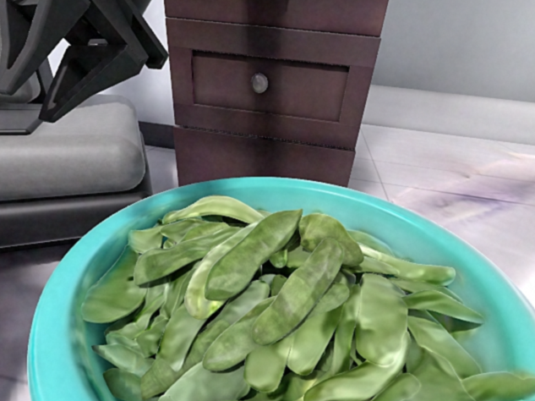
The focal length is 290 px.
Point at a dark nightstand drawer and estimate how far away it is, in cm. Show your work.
Location: (292, 103)
Edges: (170, 74), (368, 93)
Span in pixels = √((368 − 170)² + (93 − 74)²) = 199 px
Actual span ≈ 36.3 cm
Distance = focal length × actual span ÷ span in pixels = 290 × 36.3 ÷ 199 = 52.9 cm
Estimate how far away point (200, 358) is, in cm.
20.1
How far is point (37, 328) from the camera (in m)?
0.178
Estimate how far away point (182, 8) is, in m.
0.488
